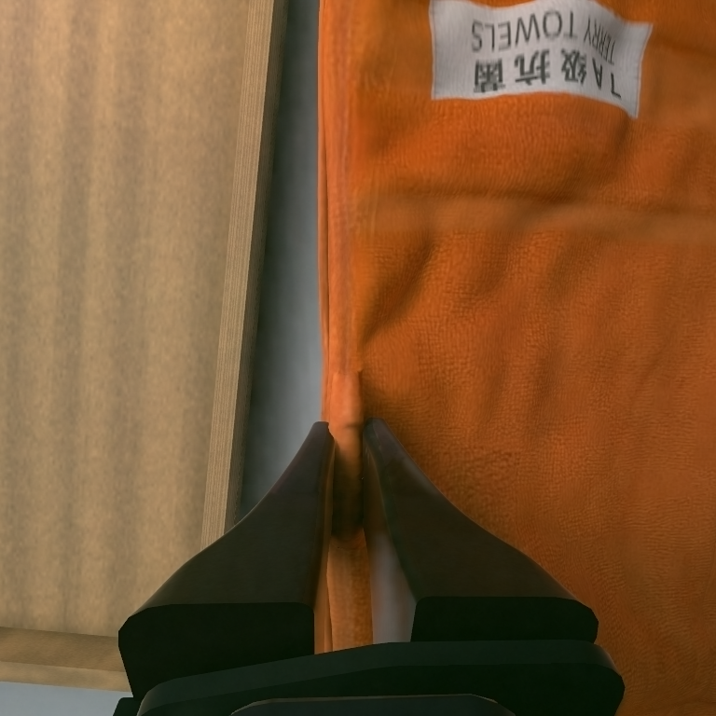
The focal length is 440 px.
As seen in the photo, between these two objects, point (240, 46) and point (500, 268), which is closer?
point (500, 268)

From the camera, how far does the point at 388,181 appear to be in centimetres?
11.9

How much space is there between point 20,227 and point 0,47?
6.4 centimetres

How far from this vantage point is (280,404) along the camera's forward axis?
185mm

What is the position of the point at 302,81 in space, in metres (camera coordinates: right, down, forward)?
(-0.022, -0.108, 0.173)

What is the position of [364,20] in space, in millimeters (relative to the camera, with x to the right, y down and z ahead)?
(2, -86, 112)

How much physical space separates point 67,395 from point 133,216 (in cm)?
7.5

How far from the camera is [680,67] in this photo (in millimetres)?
158

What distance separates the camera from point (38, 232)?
0.168 meters

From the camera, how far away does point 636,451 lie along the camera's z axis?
17.1cm

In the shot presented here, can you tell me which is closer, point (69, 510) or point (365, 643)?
point (365, 643)

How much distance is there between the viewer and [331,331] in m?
0.120

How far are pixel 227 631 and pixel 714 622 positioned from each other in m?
0.227

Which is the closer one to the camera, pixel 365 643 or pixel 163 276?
pixel 365 643

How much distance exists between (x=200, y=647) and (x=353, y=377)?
0.072 meters

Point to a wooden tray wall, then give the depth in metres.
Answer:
[240, 299], 0.156 metres

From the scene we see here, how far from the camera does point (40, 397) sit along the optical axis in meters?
0.174

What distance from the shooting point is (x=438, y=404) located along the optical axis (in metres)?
0.137
